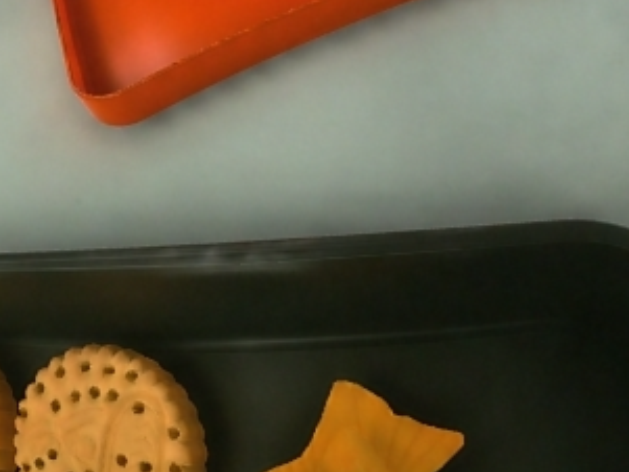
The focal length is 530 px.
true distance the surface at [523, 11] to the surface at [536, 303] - 98 millimeters
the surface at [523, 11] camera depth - 148 millimeters
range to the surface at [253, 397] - 115 millimeters
